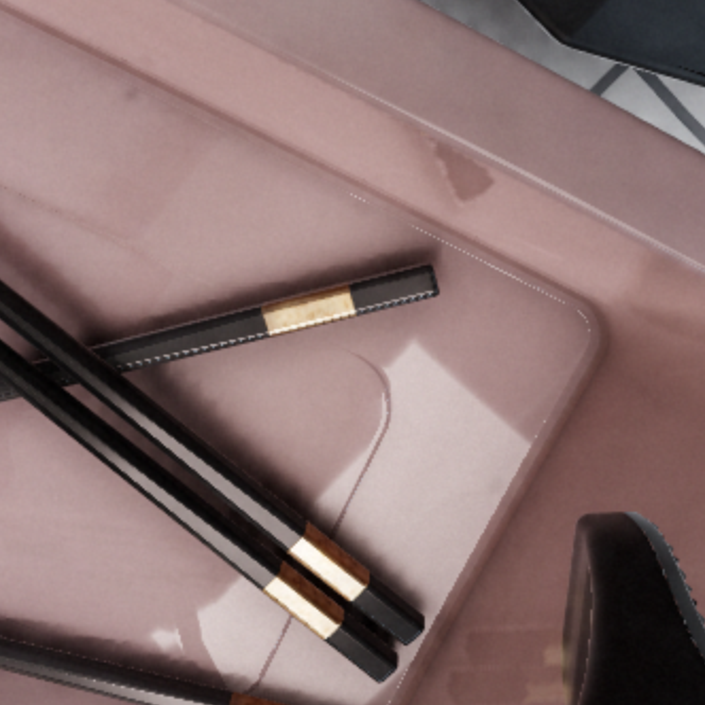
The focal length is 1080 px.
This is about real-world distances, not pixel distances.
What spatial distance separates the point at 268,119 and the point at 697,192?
8.8 centimetres

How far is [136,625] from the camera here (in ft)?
0.86

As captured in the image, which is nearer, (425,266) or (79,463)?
(425,266)

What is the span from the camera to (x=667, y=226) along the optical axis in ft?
0.47

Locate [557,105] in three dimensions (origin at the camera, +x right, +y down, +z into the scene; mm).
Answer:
(27, -32, 141)

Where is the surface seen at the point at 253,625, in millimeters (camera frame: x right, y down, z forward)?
(-24, 66, 258)

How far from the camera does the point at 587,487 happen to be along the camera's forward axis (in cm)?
21.7

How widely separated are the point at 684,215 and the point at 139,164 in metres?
0.13

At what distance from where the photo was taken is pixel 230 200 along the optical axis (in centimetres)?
23.4

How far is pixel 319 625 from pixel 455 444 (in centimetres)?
5.2

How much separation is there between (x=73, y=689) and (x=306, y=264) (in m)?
0.12

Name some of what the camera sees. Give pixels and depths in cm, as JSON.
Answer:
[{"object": "black chopstick", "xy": [94, 669], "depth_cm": 25.6}]

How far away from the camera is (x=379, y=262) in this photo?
0.24 m

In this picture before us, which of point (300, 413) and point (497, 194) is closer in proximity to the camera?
point (497, 194)

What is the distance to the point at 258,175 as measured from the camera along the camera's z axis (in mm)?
233

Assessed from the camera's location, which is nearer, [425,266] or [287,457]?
[425,266]

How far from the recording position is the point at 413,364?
0.24 meters

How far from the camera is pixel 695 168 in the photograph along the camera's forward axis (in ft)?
0.47
